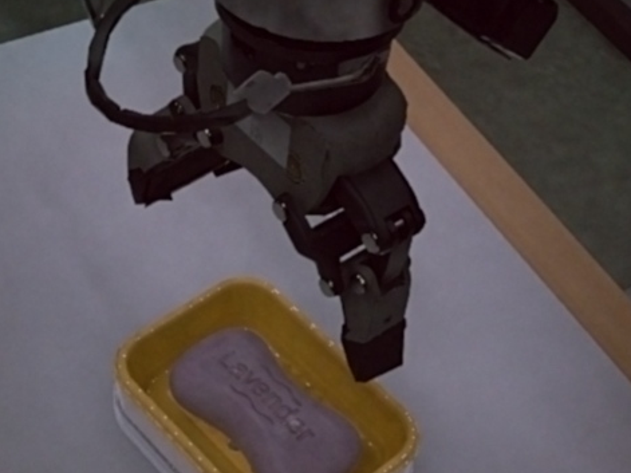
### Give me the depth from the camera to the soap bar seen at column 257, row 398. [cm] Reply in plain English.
About 59.8 cm from the camera.

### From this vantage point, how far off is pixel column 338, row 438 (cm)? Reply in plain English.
Estimated at 59.3 cm.

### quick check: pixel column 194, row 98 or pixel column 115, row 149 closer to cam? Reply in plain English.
It looks like pixel column 194, row 98 is nearer.

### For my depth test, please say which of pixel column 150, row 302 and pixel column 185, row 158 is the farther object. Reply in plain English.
Looks like pixel column 150, row 302.

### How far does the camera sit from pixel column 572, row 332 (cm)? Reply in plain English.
It's roughly 71.5 cm from the lens.

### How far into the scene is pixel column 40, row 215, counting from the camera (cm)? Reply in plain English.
73.2 cm from the camera.

